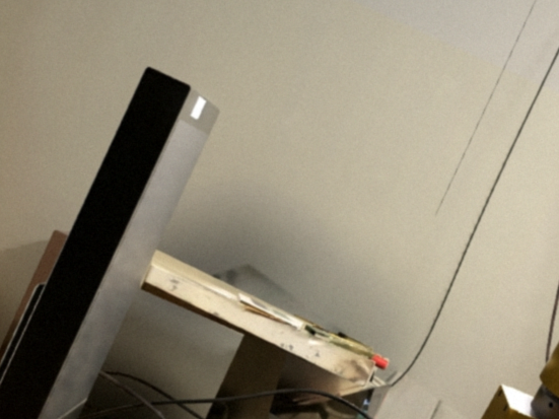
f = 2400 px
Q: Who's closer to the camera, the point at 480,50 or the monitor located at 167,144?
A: monitor located at 167,144
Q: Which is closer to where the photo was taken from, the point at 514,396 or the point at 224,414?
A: point at 514,396
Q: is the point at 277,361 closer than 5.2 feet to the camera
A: No
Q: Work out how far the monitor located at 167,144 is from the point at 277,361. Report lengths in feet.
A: 2.4
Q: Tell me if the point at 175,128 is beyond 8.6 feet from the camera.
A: No
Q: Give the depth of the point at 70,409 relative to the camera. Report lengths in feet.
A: 6.7
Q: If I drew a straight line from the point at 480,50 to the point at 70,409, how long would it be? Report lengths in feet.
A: 2.6
